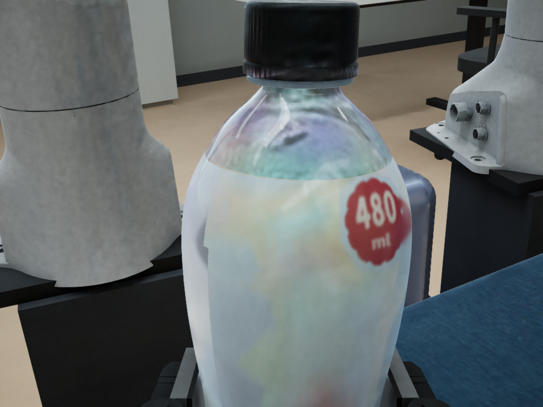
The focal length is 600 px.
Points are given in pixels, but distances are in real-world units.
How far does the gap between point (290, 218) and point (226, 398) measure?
6.1 cm

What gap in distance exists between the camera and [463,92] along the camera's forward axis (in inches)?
28.35

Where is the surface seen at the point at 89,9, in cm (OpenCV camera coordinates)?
(-12.7, -13.6, 42.2)

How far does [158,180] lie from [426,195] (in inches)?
10.95

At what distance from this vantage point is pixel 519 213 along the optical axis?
2.120ft

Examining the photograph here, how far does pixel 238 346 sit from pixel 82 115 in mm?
328

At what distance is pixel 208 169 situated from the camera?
6.34 inches

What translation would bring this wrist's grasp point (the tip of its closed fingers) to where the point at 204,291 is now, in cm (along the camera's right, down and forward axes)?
(-2.5, -3.7, -5.1)

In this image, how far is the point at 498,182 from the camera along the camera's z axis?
0.645 metres

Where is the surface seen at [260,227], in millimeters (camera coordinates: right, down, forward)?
(-3, 6, 148)

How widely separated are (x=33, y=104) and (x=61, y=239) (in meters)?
0.107

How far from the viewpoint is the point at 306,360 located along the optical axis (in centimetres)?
15.8

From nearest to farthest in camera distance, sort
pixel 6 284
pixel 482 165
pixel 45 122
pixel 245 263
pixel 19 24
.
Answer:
pixel 245 263, pixel 19 24, pixel 45 122, pixel 6 284, pixel 482 165

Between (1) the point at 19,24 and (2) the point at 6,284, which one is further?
(2) the point at 6,284

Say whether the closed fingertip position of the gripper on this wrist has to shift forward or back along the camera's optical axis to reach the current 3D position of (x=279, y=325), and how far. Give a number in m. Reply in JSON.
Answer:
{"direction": "back", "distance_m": 0.060}

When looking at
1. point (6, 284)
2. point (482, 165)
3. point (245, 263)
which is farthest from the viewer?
point (482, 165)

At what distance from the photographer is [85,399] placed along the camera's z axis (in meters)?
0.520

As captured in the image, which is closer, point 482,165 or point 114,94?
point 114,94

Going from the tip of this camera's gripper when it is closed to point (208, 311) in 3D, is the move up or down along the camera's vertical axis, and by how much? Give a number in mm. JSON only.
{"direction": "up", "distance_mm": 31}

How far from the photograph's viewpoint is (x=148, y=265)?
50.2cm

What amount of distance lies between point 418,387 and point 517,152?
0.512 m

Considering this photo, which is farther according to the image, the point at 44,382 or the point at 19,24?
the point at 44,382

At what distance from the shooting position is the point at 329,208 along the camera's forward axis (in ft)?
0.483

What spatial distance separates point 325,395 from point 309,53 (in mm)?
91

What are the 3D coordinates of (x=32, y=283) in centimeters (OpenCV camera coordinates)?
(-18.9, 6.4, 47.8)

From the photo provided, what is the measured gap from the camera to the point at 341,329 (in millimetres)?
156

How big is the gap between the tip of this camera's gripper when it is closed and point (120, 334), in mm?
328
